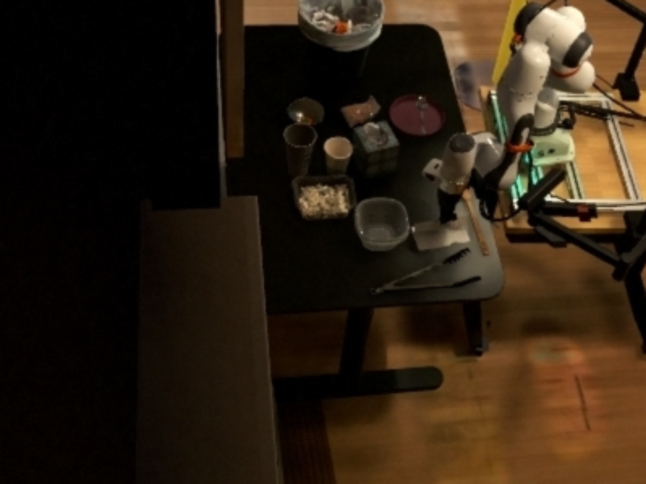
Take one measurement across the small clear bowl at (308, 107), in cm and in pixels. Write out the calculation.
Physical span ≈ 11.5 cm
Edges: (288, 113), (323, 113)
Apparent span = 323 − 288 = 35 px
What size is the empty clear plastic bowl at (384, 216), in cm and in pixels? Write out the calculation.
Physical span ≈ 16.6 cm
Edges: (354, 224), (409, 224)
Apparent span = 409 − 354 = 55 px
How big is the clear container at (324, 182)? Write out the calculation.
Physical span ≈ 18.9 cm
Edges: (294, 199), (356, 194)
Apparent span = √((356 − 294)² + (199 − 194)²) = 62 px
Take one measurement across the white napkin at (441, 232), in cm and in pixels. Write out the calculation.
Physical span ≈ 16.1 cm
Edges: (414, 237), (464, 228)
Apparent span = √((464 − 414)² + (237 − 228)²) = 51 px
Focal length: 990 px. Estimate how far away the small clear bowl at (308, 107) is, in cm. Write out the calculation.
Depth = focal length × physical span / apparent span = 990 × 11.5 / 35 = 325.3 cm
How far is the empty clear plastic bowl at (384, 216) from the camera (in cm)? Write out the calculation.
Depth = focal length × physical span / apparent span = 990 × 16.6 / 55 = 298.8 cm
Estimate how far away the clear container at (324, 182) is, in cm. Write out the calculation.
Depth = focal length × physical span / apparent span = 990 × 18.9 / 62 = 301.8 cm
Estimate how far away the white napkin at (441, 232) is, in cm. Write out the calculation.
Depth = focal length × physical span / apparent span = 990 × 16.1 / 51 = 312.5 cm
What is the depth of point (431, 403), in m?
3.469
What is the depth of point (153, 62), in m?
1.069
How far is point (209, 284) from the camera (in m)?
1.199
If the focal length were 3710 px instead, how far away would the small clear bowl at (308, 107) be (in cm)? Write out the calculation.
Depth = focal length × physical span / apparent span = 3710 × 11.5 / 35 = 1219.0 cm
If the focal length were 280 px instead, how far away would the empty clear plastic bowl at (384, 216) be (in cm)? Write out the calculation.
Depth = focal length × physical span / apparent span = 280 × 16.6 / 55 = 84.5 cm
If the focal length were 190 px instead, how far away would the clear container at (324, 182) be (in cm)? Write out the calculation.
Depth = focal length × physical span / apparent span = 190 × 18.9 / 62 = 57.9 cm
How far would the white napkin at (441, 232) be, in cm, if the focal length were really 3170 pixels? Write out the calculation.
Depth = focal length × physical span / apparent span = 3170 × 16.1 / 51 = 1000.7 cm
